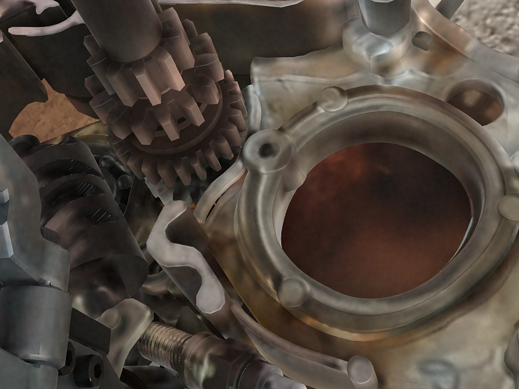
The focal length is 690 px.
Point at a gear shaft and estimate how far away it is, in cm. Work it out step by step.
Position in the image: (172, 116)
Opposite edges: (93, 110), (216, 51)
Size in pixels = √((216 − 93)² + (110 − 51)²) = 136 px
Physical size ≈ 3.9 cm
Depth = focal length × physical size / size in pixels = 690 × 3.9 / 136 = 19.8 cm
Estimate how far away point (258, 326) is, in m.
0.174
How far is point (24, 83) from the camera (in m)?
0.243
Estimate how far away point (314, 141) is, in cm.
21.8
